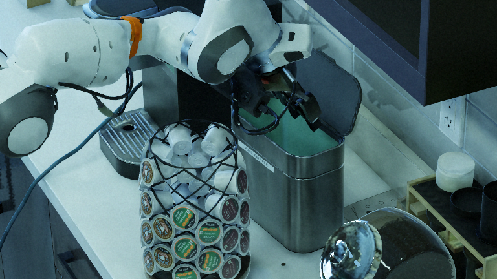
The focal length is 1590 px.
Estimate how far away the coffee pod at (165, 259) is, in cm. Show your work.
Actual size ≈ 5.0 cm
Edge pixels: (156, 244), (171, 269)
Size in the image = √((171 − 156)² + (269 − 244)²) = 29 px
Depth = focal length × actual size / size in the image = 1590 × 5.0 / 29 = 274.1 cm
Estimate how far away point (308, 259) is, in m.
2.925
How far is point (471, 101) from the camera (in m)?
2.785
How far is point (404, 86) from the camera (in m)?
2.250
